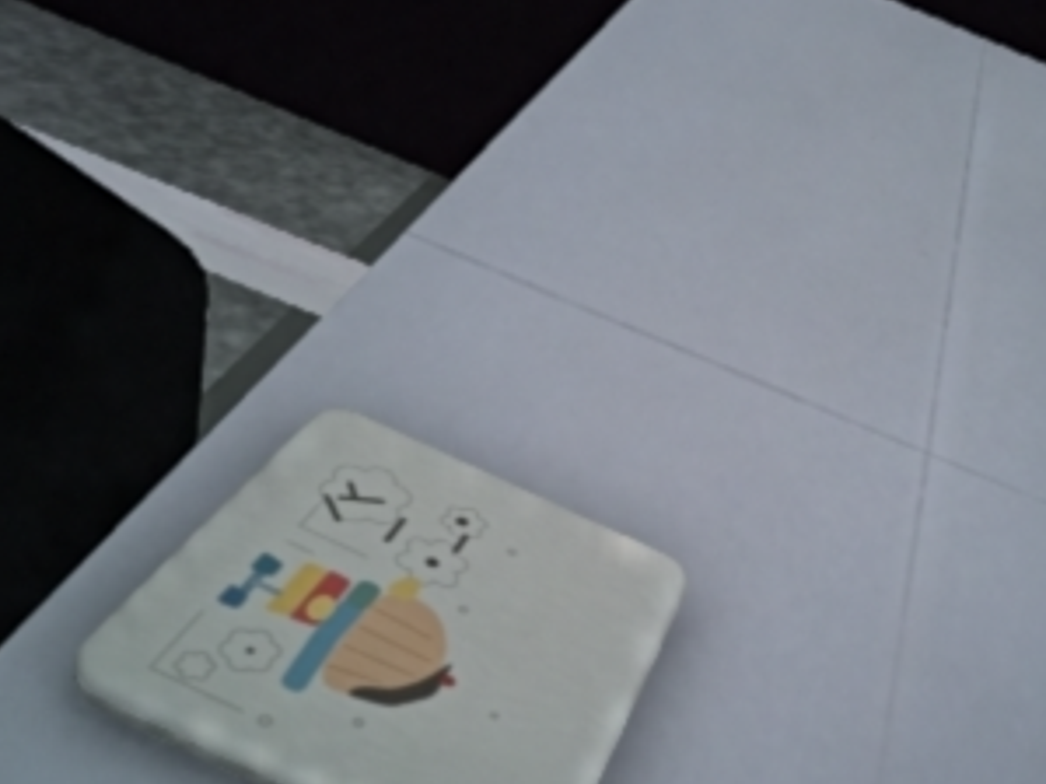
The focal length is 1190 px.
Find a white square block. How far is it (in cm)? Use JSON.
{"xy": [320, 638], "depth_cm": 13.6}
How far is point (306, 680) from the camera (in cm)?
13.1
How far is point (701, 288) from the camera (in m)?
0.228
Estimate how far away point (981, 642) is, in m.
0.180
